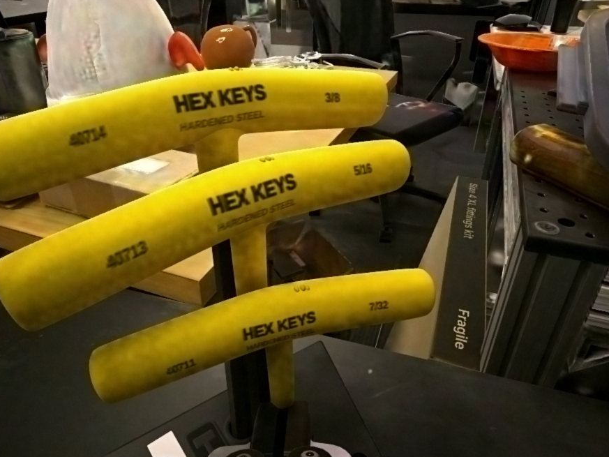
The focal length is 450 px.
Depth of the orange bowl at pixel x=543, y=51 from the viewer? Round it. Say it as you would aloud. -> sixty-three centimetres
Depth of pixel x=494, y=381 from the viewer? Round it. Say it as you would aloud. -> thirty centimetres
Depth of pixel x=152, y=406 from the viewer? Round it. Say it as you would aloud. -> twenty-eight centimetres
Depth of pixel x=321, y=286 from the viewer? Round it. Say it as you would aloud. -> thirteen centimetres
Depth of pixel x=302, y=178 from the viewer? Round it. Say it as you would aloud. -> thirteen centimetres
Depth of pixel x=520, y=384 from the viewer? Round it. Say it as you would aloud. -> thirty centimetres
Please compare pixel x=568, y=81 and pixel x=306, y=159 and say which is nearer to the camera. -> pixel x=306, y=159
